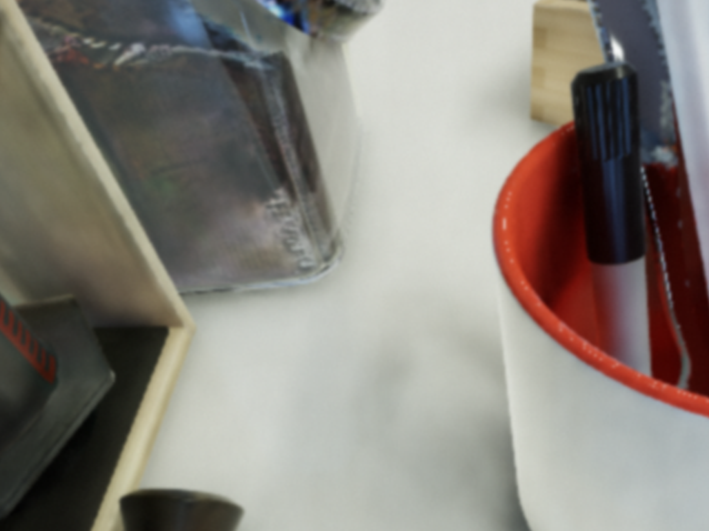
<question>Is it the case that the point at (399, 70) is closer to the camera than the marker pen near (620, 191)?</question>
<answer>No.</answer>
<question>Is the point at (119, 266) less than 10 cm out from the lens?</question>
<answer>No.</answer>
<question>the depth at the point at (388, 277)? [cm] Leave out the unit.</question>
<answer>28.5</answer>
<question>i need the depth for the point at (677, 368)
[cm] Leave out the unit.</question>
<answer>20.3</answer>
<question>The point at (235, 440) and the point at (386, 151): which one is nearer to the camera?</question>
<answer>point at (235, 440)</answer>
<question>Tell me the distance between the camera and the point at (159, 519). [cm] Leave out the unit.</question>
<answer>17.8</answer>
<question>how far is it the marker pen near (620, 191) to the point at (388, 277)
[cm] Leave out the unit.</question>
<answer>15.1</answer>
